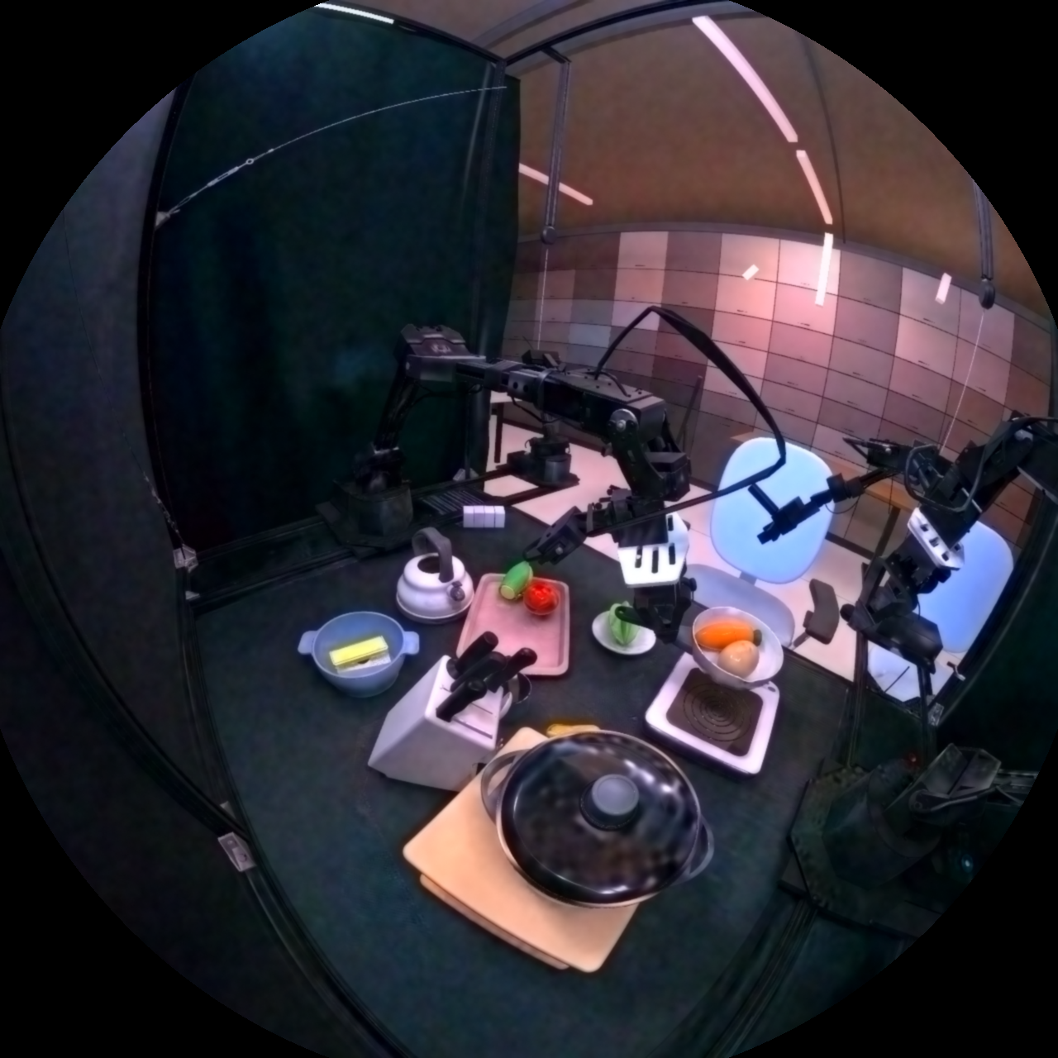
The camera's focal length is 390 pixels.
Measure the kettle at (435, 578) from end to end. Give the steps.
True size ~ 11.2 cm
Edges: (404, 568), (473, 591)
Size in pixels = sqrt((473 - 404)**2 + (591 - 568)**2) = 73 px
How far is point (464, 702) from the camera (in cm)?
25.7
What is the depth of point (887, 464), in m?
0.234
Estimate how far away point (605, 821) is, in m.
0.162
